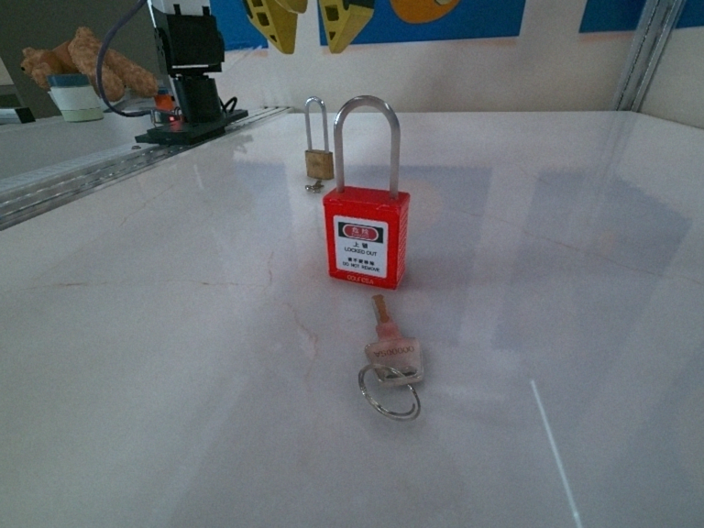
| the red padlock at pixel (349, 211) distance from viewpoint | 15.4 cm |
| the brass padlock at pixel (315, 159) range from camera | 32.1 cm |
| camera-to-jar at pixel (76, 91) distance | 66.9 cm |
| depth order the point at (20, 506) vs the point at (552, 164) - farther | The point at (552, 164) |
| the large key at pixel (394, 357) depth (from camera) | 12.6 cm |
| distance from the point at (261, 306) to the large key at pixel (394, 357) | 7.2 cm |
